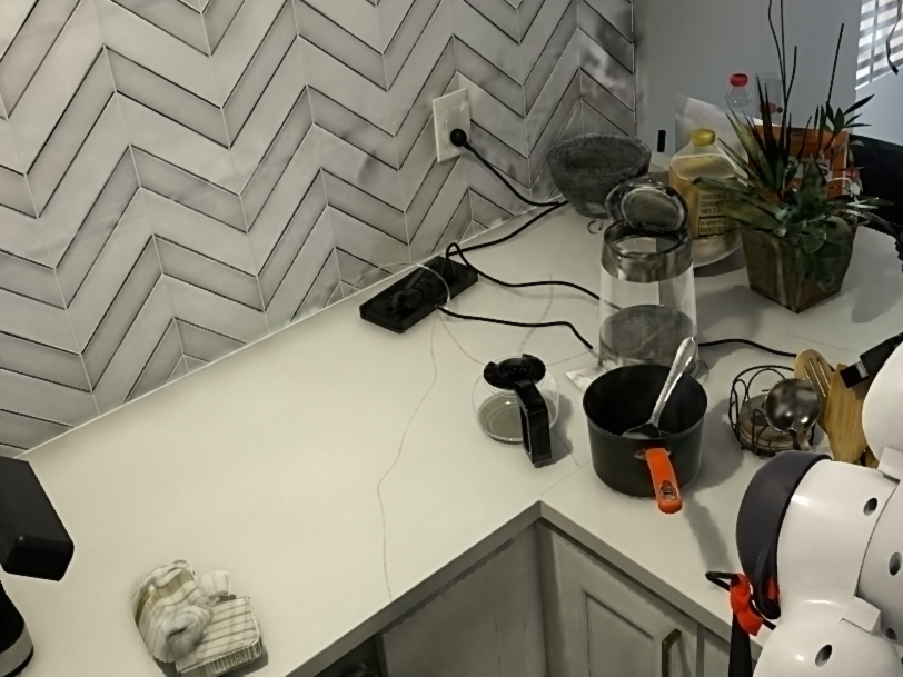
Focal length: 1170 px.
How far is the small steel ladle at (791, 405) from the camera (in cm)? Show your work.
Actual span: about 6.6 cm
Edges: (764, 405), (821, 405)
Apparent span = 821 - 764 = 57 px
Distance = focal length * actual span / apparent span = 1170 * 6.6 / 57 = 135.5 cm
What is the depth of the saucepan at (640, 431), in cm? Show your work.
Actual span: about 19.3 cm
Edges: (633, 496), (649, 363)
Apparent span = sqrt((649 - 633)^2 + (496 - 363)^2) = 134 px
Distance = focal length * actual span / apparent span = 1170 * 19.3 / 134 = 168.5 cm
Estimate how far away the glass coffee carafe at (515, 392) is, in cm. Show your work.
Actual span: about 13.4 cm
Edges: (515, 354), (515, 445)
Apparent span = 445 - 354 = 91 px
Distance = focal length * actual span / apparent span = 1170 * 13.4 / 91 = 172.3 cm
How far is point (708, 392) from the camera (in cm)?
177.8
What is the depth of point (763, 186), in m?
1.919
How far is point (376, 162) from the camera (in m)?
2.018
